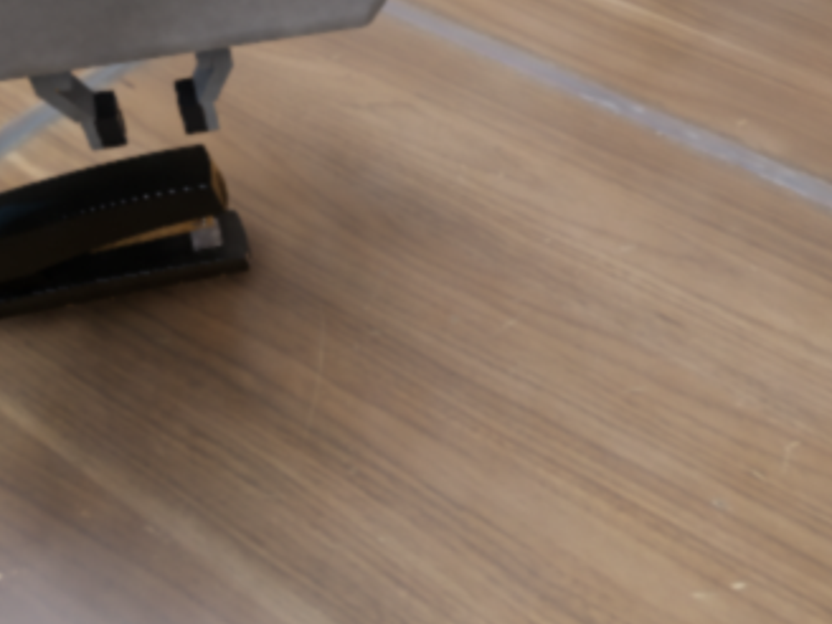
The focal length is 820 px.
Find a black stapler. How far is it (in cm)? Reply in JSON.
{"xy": [72, 219], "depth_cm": 36.1}
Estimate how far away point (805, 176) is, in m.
0.475
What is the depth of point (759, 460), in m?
0.368
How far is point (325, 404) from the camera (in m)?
0.375
